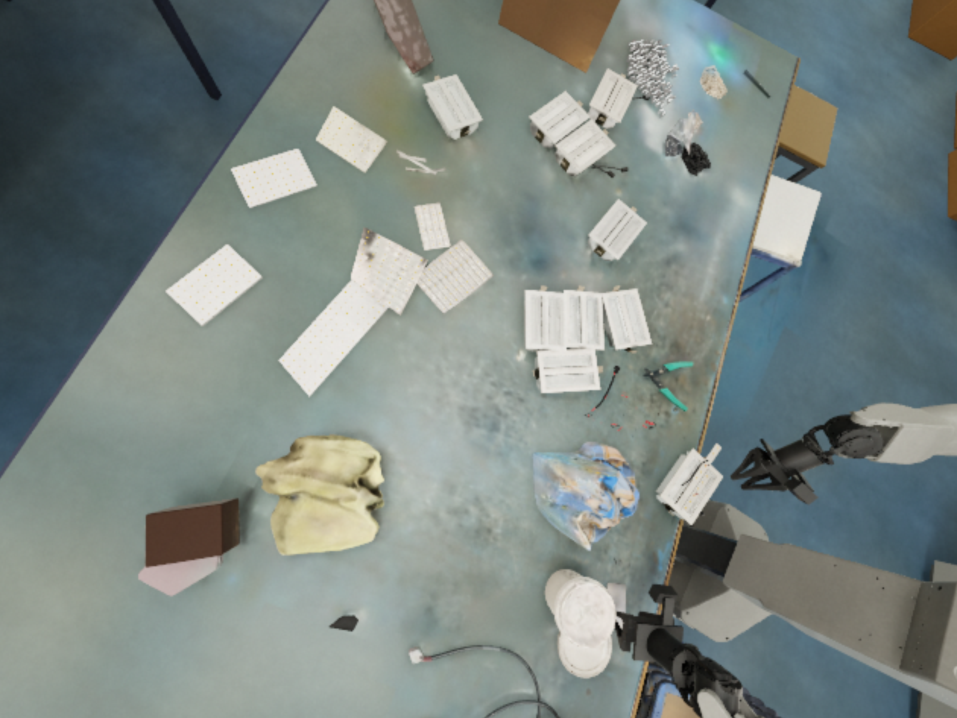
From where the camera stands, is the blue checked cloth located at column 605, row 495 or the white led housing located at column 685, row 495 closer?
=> the blue checked cloth
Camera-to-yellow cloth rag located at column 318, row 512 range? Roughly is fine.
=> 28 in
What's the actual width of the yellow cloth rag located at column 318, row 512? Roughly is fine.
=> 9 in
